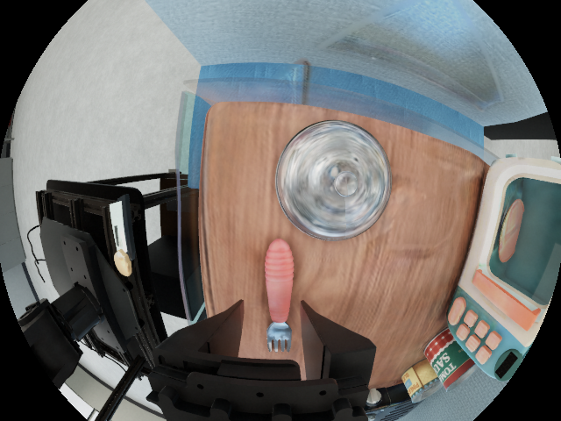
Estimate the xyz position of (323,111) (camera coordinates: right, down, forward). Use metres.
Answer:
(0.032, -0.074, 0.132)

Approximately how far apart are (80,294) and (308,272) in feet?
0.96

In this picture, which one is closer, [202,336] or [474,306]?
[202,336]

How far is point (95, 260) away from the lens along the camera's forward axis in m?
0.17

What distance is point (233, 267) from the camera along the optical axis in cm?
16.0

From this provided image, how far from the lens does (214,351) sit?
0.07m

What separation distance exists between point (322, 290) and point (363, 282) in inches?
1.54

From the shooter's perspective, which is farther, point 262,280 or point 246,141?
point 262,280

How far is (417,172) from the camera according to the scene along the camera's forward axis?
0.14 m

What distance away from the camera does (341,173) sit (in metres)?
0.12

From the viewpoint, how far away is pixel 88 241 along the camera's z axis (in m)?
0.17

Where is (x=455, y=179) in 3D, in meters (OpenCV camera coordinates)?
(0.171, -0.031, 0.137)

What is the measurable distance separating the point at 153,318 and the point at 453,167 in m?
0.47

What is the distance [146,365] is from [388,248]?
1.895ft

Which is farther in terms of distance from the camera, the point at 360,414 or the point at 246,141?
the point at 246,141

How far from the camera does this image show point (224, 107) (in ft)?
0.43

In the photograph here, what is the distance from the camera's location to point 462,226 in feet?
0.48

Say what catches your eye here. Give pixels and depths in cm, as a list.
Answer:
- yellow pineapple can [423, 378]: 16.2 cm
- silver pot lid [327, 202]: 13.2 cm
- utensil [281, 297]: 14.9 cm
